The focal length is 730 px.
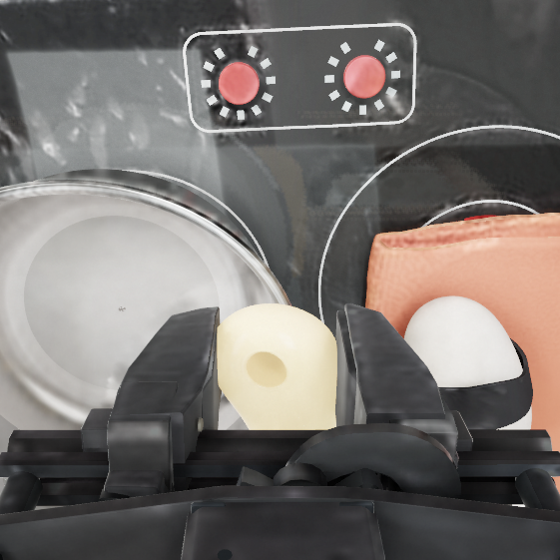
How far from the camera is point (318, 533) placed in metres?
0.104

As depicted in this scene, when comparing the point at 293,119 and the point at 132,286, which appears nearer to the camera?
the point at 293,119

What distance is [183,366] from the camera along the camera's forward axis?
0.141 m

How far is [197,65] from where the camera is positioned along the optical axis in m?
0.214

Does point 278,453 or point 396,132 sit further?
point 396,132

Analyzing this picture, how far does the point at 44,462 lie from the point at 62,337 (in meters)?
0.125

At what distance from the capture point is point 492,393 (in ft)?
0.704

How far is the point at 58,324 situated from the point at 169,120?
8.0cm

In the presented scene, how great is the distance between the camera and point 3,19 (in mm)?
207

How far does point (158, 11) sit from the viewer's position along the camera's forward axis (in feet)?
0.680

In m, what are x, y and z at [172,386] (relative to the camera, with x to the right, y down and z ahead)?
(-0.020, 0.019, 0.133)

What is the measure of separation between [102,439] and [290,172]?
119 mm

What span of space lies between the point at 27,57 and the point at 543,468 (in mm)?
175

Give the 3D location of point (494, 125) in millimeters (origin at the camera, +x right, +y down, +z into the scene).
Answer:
(65, -47, 222)

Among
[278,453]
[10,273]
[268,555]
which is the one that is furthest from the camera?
[10,273]

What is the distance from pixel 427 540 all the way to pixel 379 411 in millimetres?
22

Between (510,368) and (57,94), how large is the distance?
0.516 ft

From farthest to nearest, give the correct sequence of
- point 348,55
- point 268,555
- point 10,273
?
point 10,273, point 348,55, point 268,555

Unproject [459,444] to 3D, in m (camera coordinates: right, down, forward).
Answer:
(0.032, 0.029, 0.132)

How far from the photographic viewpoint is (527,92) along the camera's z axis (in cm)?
21.9

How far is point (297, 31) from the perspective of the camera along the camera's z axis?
21.0cm

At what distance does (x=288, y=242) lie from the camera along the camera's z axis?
9.32 inches

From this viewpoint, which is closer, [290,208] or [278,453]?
[278,453]
